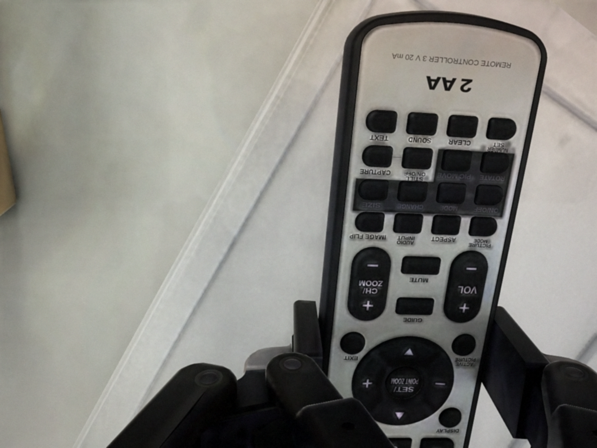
Input: Find out if the black silver remote @ (x=399, y=158) is farther than 23 cm from the camera
Reply YES or NO.
Output: NO.
Input: Tell me how far into the scene point (x=536, y=363) sits, measured from the camera. (in cm) Roughly is fine. Leave out the unit.
Output: 13
Input: So how far is point (x=166, y=136) from the black silver remote @ (x=399, y=158)? (in cm) Roughly is fine. Leave out the unit.
Output: 20
Input: Let me check the distance from point (x=547, y=237) to point (x=114, y=131). (in cm) Roughly is fine. Leave out the unit.
Output: 23
Input: Distance of point (x=222, y=36) from the lens? (in cm) Roughly is fine. Leave out the unit.
Output: 29
